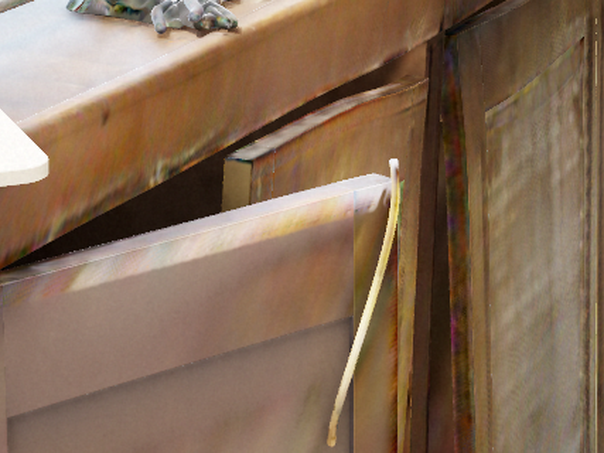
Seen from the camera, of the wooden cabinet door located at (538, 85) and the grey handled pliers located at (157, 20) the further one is the wooden cabinet door.
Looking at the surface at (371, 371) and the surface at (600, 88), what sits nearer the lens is the surface at (371, 371).
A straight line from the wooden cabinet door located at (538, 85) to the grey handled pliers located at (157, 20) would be 0.7 m long.
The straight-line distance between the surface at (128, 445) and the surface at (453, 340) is 0.8 m.
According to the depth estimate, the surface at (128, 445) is 1.9 m from the camera.
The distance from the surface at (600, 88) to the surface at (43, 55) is 1.1 m.
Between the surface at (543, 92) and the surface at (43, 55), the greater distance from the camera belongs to the surface at (543, 92).
